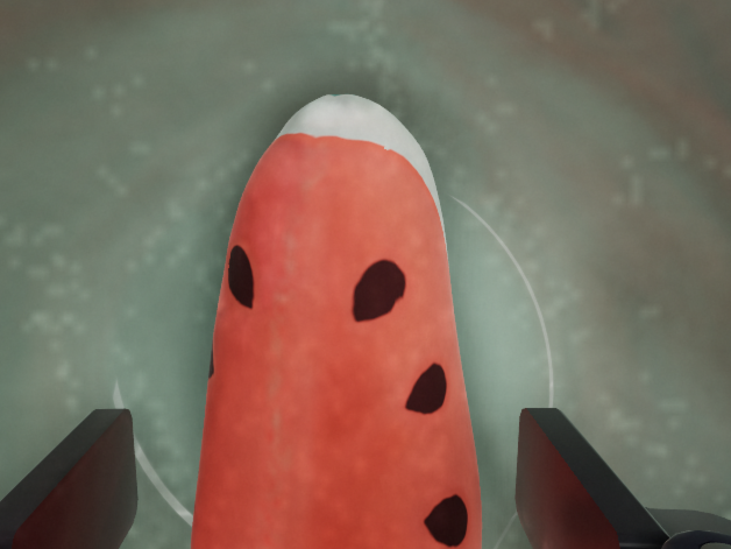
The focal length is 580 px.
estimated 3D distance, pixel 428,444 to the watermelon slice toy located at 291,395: 24 mm
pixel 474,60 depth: 86 mm
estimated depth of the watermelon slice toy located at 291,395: 89 mm
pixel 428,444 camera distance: 96 mm
